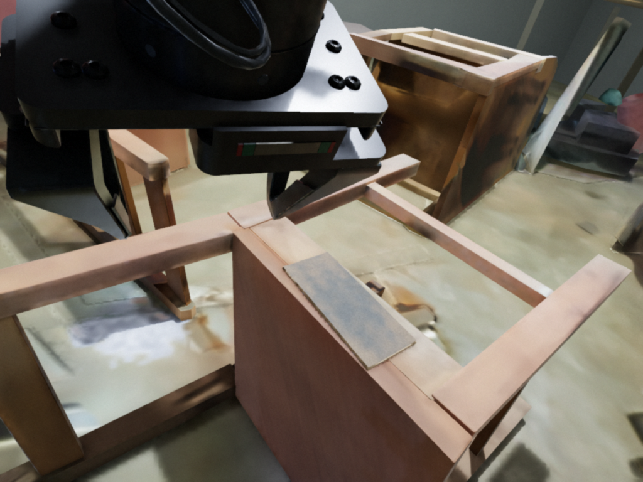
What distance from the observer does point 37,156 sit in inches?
4.20

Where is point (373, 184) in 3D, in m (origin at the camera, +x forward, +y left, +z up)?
(0.641, -0.089, 0.097)

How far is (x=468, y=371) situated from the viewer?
347 mm

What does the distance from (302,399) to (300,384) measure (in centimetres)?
2.2

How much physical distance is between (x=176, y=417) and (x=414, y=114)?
116.2 cm

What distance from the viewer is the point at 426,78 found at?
122.9cm

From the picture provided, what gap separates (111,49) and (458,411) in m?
0.334

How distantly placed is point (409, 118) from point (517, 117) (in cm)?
36.0

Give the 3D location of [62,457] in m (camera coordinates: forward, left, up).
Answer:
(0.507, 0.349, -0.292)

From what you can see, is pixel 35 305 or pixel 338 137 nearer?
pixel 338 137

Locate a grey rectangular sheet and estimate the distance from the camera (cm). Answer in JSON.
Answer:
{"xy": [385, 340], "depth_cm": 36.1}

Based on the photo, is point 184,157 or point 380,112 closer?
point 380,112

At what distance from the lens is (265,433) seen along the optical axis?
59.9 centimetres

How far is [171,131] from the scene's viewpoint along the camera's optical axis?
1.166 meters

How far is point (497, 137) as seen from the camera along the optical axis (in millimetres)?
1189

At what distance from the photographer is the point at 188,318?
0.777 meters

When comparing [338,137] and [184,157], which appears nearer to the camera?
[338,137]

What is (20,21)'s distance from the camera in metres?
0.095
